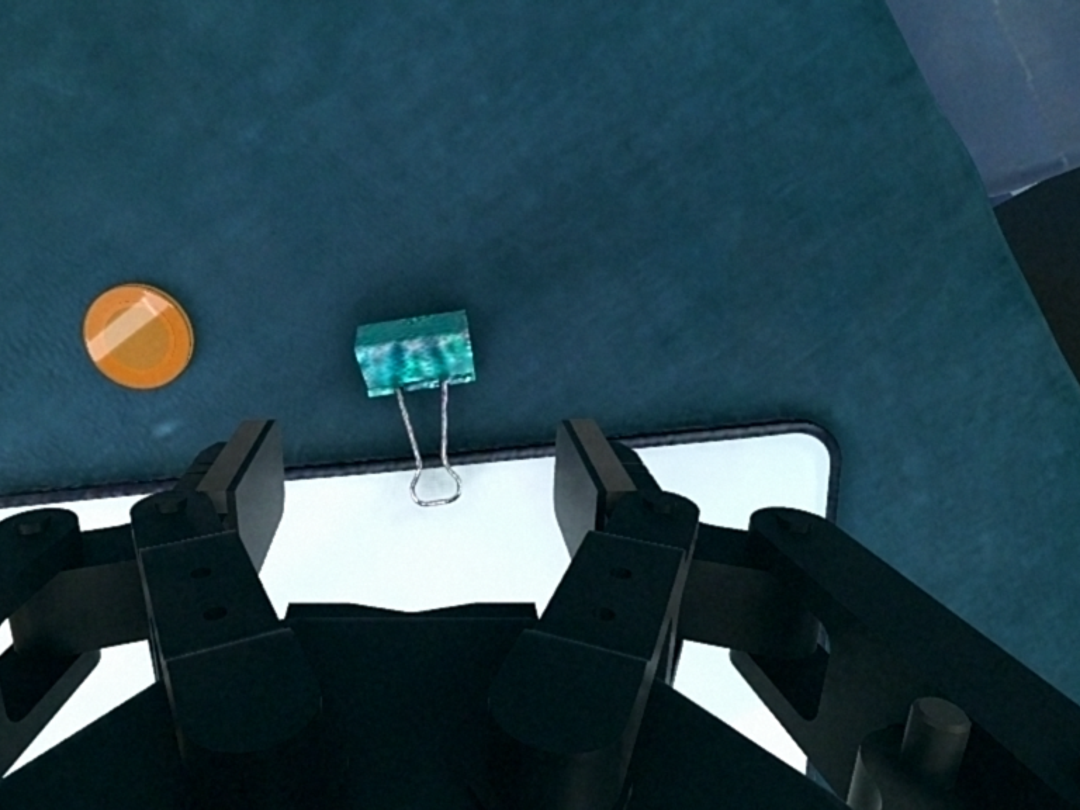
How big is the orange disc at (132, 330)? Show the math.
Actual span ≈ 3.0 cm
Edges: (98, 296), (176, 375)
Span in pixels = √((176 - 98)² + (375 - 296)²) = 111 px
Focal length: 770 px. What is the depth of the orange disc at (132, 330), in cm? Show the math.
Depth = focal length · actual span / span in pixels = 770 · 3.0 / 111 = 20.8 cm
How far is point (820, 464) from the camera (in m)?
0.24
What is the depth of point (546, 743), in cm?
6.2
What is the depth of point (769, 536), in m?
0.11
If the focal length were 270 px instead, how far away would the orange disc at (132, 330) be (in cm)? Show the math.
Depth = focal length · actual span / span in pixels = 270 · 3.0 / 111 = 7.3 cm
